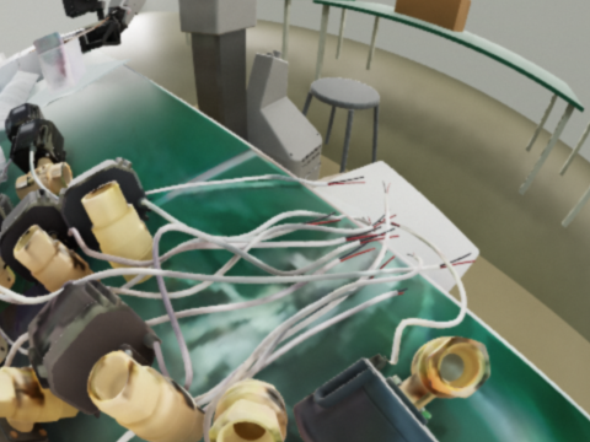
### Order the spot at pixel x=155, y=415 and the spot at pixel x=436, y=344 by distance to the camera: which is closest?
The spot at pixel x=155, y=415.

### Order the spot at pixel x=448, y=193 and the valve at pixel x=66, y=335 by distance to the camera: which is closest?
The valve at pixel x=66, y=335.

### Order the spot at pixel x=354, y=101 and the spot at pixel x=90, y=351 by distance to the camera: which is closest?
The spot at pixel x=90, y=351.

### Order the spot at pixel x=478, y=213 and the spot at pixel x=169, y=437 by distance to the camera: which is closest?
The spot at pixel x=169, y=437.

### What's the length of the vector from the spot at pixel x=448, y=193 to the valve at pixel x=66, y=335 in inches?
67.2 inches.

### The spot at pixel x=478, y=213 from the spot at pixel x=169, y=437, distance in inches?
67.0 inches.

